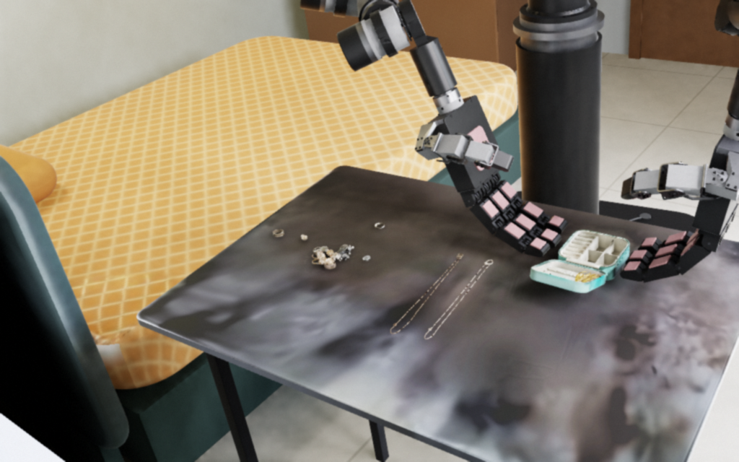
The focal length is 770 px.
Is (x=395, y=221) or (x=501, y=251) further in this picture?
(x=395, y=221)

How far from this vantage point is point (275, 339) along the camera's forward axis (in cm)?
124.0

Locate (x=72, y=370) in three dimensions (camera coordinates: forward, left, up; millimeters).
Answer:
(1676, 645, -303)

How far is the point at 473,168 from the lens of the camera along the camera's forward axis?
50.44 inches

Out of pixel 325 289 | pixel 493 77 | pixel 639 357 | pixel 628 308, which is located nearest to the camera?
pixel 639 357

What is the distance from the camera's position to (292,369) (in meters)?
1.171

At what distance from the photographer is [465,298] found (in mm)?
1263

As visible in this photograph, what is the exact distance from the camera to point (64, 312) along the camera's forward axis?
1582 mm

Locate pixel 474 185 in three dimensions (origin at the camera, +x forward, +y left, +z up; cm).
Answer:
(127.8, -17.4, 7.6)

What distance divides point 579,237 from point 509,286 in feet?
0.519

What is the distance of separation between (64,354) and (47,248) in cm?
26.9

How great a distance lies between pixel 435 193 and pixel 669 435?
73.8 cm

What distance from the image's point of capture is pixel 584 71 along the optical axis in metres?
1.508

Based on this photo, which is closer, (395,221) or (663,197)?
(663,197)

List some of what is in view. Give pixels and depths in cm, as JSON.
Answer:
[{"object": "green jewelry case", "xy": [603, 250], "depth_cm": 131.8}]

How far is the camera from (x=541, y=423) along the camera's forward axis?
3.319 ft

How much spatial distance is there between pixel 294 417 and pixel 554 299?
1096 mm

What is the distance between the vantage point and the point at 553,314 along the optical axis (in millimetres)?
1198
